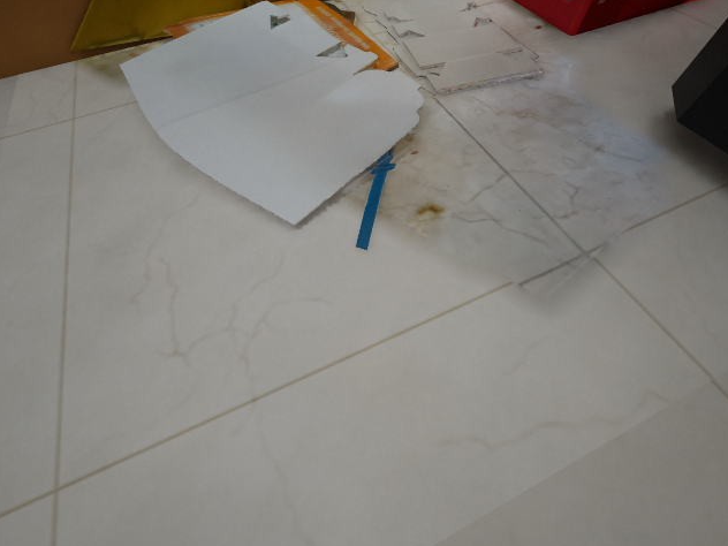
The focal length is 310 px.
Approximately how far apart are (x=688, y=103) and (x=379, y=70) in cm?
43.5

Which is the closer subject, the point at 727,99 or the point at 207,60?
the point at 727,99

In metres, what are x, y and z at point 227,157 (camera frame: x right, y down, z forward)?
(-0.197, -0.175, 0.443)

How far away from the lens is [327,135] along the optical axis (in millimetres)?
461

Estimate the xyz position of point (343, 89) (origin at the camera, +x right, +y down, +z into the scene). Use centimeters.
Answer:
(-3.3, -30.7, 49.6)

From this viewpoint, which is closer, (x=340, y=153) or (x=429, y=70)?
(x=340, y=153)

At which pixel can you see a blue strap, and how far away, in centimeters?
(370, 215), 42.3 centimeters

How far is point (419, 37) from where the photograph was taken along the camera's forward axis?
0.63 m

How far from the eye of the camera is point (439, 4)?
0.70 m

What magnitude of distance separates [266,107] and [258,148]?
8.3cm

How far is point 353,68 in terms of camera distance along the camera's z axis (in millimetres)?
512

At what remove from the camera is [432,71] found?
58.3cm

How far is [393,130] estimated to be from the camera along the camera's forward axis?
45.7 centimetres

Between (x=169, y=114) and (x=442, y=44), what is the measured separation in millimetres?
530

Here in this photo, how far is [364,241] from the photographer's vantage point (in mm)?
403

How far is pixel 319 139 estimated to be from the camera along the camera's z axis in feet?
1.50

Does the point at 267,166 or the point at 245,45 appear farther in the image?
the point at 245,45

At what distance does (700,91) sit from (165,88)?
30.59 inches
